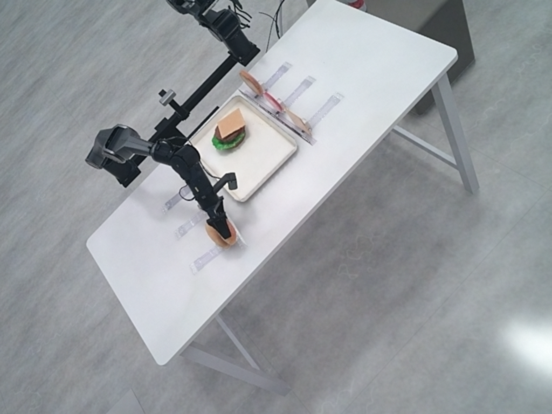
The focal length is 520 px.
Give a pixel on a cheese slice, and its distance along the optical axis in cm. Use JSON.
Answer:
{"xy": [233, 119], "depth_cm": 163.4}

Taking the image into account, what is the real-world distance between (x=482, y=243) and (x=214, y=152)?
1.043 meters

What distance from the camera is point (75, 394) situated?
2458 mm

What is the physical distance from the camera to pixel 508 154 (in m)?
2.026

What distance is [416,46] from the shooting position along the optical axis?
150.0 centimetres

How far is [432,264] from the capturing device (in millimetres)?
1960

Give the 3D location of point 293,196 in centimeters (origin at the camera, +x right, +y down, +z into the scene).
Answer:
(4.9, -3.0, 145.0)

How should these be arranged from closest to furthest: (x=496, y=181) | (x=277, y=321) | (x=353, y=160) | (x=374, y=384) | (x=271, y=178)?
(x=353, y=160) < (x=271, y=178) < (x=374, y=384) < (x=496, y=181) < (x=277, y=321)

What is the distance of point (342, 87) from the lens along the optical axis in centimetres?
155.9

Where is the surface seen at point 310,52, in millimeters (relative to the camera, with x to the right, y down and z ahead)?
(114, -510, 1695)

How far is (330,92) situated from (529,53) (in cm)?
114.6

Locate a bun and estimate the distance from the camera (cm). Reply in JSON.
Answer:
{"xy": [247, 80], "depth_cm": 164.3}

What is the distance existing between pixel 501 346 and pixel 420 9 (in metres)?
1.277

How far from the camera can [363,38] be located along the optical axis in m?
1.614

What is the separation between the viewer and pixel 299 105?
1603 millimetres

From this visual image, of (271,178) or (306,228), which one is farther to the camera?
(306,228)

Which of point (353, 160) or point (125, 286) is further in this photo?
point (125, 286)

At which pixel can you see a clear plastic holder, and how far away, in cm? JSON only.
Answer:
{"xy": [285, 122], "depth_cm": 159.7}

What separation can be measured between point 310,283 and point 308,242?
192mm

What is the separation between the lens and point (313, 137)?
1519 millimetres
